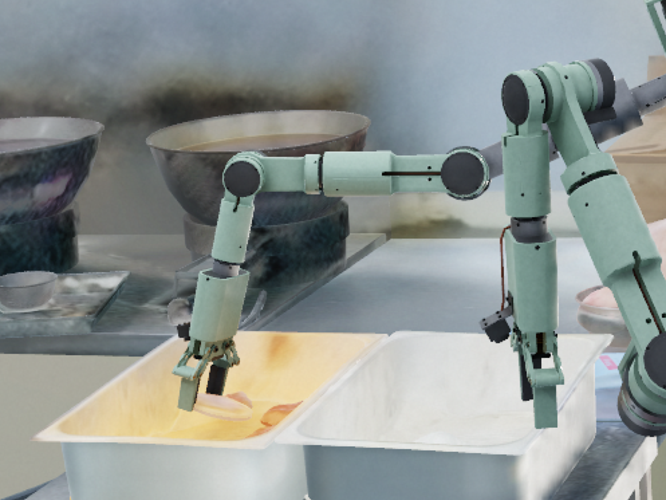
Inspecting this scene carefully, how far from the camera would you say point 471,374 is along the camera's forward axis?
10.798 ft

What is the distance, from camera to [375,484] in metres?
2.835

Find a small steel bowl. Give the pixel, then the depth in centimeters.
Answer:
(22, 286), 416.2 centimeters

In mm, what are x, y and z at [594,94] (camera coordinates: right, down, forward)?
(261, -155, 2256)

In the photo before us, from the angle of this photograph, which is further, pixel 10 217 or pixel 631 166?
pixel 10 217

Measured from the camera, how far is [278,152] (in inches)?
162.11

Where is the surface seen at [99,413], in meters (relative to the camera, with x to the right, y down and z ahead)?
(-0.320, 0.225, 3.098)

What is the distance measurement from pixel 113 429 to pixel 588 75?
1.123 meters

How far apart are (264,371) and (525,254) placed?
1.178m

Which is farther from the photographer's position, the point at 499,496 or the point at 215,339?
the point at 215,339

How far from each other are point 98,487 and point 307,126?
1686mm

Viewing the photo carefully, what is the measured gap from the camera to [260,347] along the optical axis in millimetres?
3362

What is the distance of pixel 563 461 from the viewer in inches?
118.46

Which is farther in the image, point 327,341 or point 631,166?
point 631,166

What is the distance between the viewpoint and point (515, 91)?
2.238 m

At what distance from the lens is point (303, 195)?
418.3 cm

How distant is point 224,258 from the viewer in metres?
3.145

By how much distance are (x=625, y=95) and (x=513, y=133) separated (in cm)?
91.0
